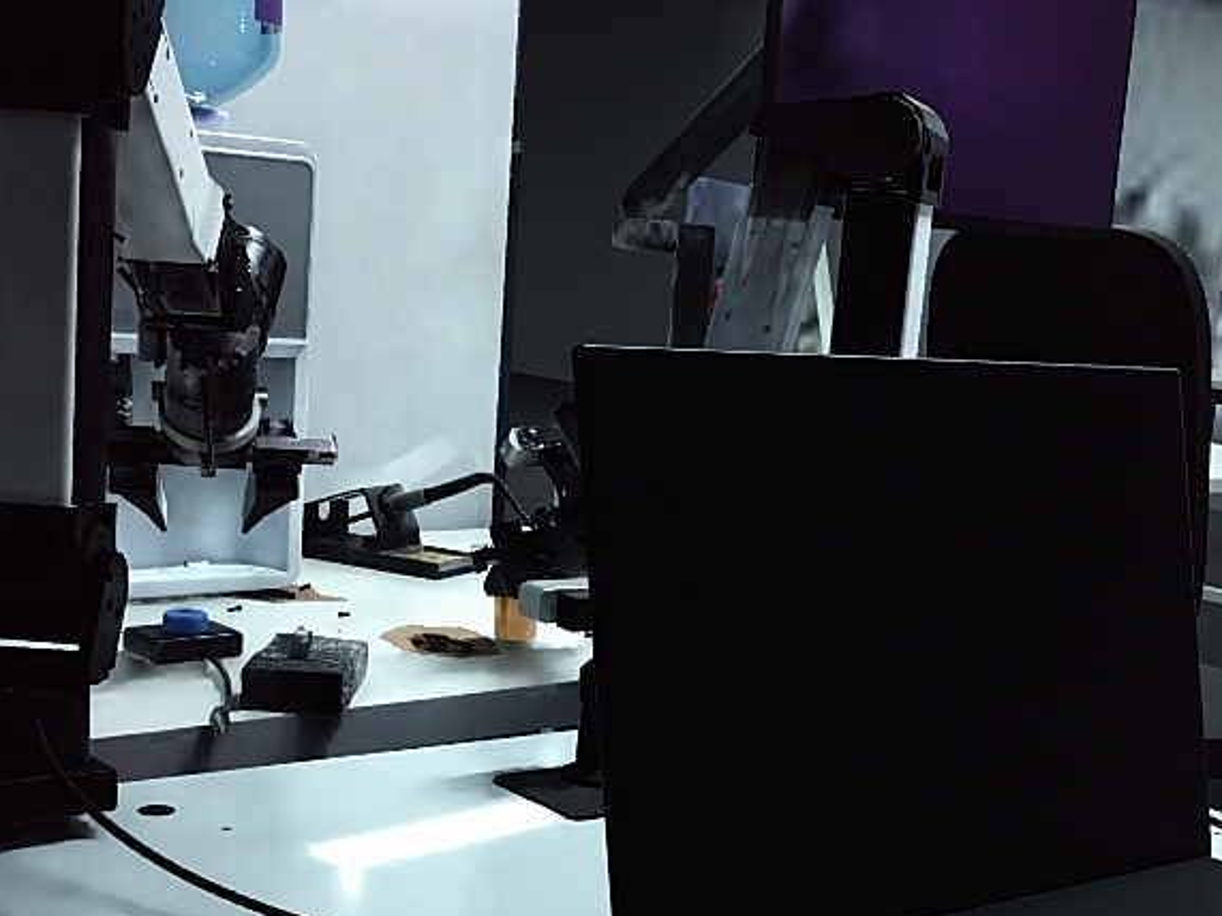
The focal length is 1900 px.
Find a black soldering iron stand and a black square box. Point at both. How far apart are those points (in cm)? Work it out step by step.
Black soldering iron stand: at (401, 536), depth ≈ 179.0 cm
Black square box: at (135, 640), depth ≈ 135.1 cm
Difference across the image ≈ 14.3 cm
Depth difference = 179.0 - 135.1 = 43.9 cm
Total distance = sqrt(difference across the image^2 + depth difference^2) = sqrt(14.3^2 + 43.9^2) = 46.2 cm
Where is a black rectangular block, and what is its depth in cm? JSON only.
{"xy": [317, 681], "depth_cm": 124.3}
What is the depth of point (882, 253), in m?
1.268
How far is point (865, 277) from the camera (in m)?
1.273
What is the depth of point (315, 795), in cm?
102.5
